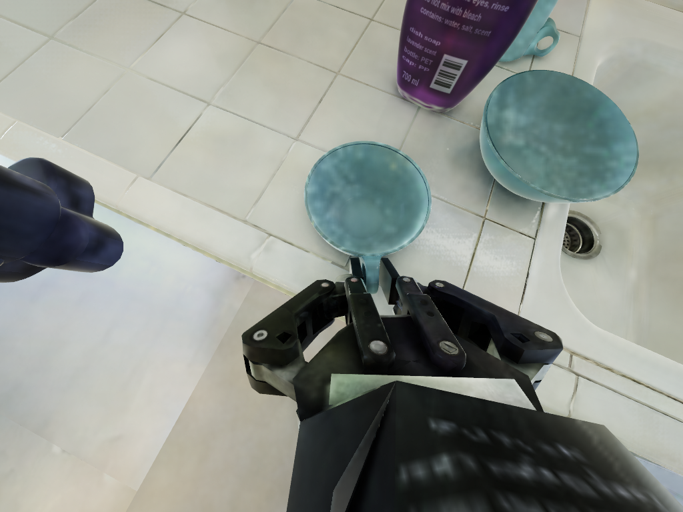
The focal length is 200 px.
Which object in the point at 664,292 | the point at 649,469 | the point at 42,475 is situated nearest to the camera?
the point at 664,292

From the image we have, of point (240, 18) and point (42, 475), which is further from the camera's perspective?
point (42, 475)

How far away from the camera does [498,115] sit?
0.718 feet

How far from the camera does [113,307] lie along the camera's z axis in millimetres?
1029

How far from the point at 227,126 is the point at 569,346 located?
0.416 m

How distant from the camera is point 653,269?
1.281 feet

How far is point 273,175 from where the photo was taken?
216mm

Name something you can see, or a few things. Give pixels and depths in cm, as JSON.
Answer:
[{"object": "blue cup", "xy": [362, 201], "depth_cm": 20.6}, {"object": "blue bowl", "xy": [544, 142], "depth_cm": 22.8}]

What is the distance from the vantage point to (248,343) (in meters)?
0.077

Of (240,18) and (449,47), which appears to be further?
(240,18)

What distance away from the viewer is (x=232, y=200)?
8.14 inches

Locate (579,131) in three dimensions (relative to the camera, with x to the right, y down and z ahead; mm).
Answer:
(257, -135, 215)

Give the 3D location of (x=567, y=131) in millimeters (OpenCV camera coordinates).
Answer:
(250, -138, 220)

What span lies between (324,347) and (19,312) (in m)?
1.889

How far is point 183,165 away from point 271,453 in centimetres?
122.9

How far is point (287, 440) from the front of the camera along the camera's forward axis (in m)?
0.923

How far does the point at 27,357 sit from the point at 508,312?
6.182 ft

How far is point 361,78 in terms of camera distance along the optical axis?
0.252 metres
